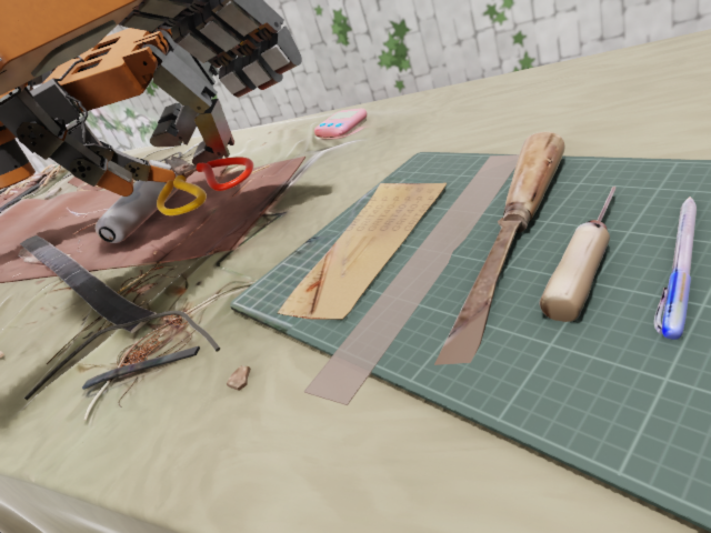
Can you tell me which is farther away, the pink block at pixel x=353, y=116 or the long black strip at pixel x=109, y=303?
The pink block.
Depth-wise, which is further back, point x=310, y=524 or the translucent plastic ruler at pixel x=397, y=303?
The translucent plastic ruler at pixel x=397, y=303.
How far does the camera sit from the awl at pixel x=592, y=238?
Around 337 millimetres.
